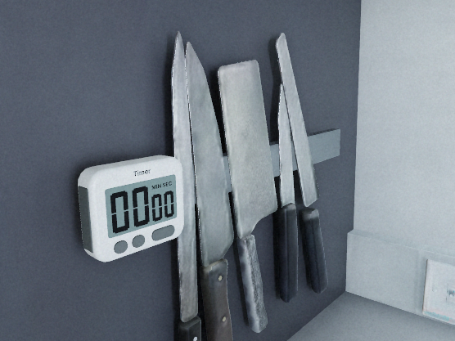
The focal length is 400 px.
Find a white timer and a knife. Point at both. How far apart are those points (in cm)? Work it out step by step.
White timer: pixel (152, 186), depth ≈ 28.9 cm
Knife: pixel (304, 177), depth ≈ 48.7 cm
Gap in the image plane ≈ 17.2 cm
Depth gap = 48.7 − 28.9 = 19.8 cm
Straight-line distance = √(gap in the image plane² + depth gap²) = √(17.2² + 19.8²) = 26.2 cm
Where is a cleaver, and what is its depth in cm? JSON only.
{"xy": [252, 206], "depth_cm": 41.8}
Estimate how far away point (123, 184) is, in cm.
27.3
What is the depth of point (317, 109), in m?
0.52
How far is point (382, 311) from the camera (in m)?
0.58
